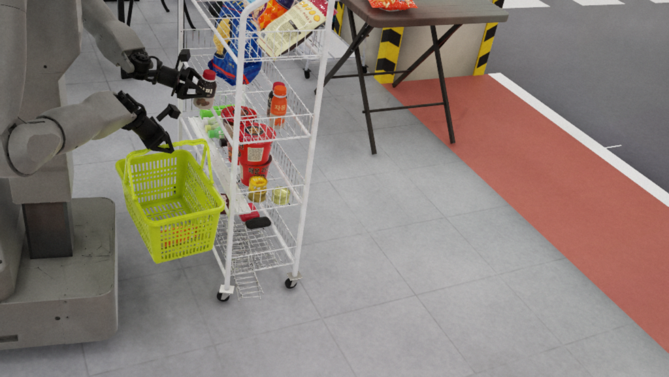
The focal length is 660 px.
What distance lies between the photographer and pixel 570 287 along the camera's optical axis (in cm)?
266.1

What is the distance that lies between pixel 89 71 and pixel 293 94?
1.124m

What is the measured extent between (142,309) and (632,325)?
5.921 feet

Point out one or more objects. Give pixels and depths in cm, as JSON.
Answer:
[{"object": "red-capped bottle", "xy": [206, 102], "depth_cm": 207.8}, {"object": "orange bottle", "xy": [281, 101], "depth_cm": 206.4}, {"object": "green basket", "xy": [151, 233], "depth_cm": 191.6}, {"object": "snack rack", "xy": [223, 293], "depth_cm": 230.6}, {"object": "folding table", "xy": [450, 9], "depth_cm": 308.2}]

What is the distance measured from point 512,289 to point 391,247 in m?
0.504

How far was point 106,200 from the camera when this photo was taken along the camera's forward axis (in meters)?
2.318

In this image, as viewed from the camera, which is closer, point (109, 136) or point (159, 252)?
point (159, 252)

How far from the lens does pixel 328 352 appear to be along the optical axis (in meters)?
2.211

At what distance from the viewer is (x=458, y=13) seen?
3.050 metres

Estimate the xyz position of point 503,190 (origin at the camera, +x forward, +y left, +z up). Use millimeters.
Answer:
(3191, -812, -11)

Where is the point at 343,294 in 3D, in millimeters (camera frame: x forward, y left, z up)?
(2448, -33, -392)

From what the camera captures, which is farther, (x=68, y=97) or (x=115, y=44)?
(x=68, y=97)

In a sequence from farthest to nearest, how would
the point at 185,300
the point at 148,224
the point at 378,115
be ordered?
1. the point at 378,115
2. the point at 185,300
3. the point at 148,224

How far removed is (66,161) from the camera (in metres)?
1.845

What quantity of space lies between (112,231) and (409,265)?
1.135 metres

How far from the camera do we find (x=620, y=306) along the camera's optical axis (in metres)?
2.602

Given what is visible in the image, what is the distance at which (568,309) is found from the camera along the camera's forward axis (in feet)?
8.353

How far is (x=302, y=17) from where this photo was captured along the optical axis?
6.266 ft
